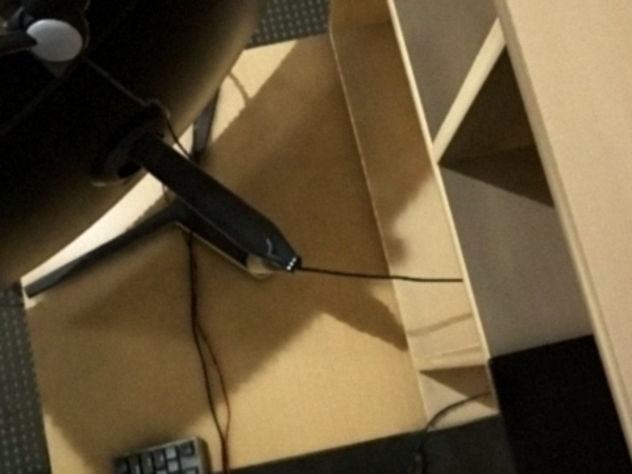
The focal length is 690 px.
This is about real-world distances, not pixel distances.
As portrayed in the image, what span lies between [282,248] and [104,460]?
487 mm

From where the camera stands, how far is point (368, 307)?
1130 millimetres

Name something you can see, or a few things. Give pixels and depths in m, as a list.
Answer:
- monitor [7,219]: 0.757 m

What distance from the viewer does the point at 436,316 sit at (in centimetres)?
110.9

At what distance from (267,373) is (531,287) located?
1.864 feet

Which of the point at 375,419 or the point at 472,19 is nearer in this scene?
the point at 472,19

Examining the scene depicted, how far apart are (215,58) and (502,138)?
41.5 cm

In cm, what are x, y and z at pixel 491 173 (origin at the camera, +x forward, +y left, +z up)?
(67.0, -17.3, 6.3)

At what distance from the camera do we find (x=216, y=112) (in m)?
1.198

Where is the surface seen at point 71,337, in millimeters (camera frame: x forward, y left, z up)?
(1124, 387, -160)

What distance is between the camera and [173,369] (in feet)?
3.650

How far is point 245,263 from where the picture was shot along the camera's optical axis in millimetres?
1114

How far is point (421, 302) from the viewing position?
1114mm

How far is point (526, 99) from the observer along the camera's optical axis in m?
0.405

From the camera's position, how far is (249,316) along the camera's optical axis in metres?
1.128

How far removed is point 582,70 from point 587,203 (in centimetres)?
8.1

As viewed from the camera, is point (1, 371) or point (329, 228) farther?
point (1, 371)

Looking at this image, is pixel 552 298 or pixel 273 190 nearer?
pixel 552 298
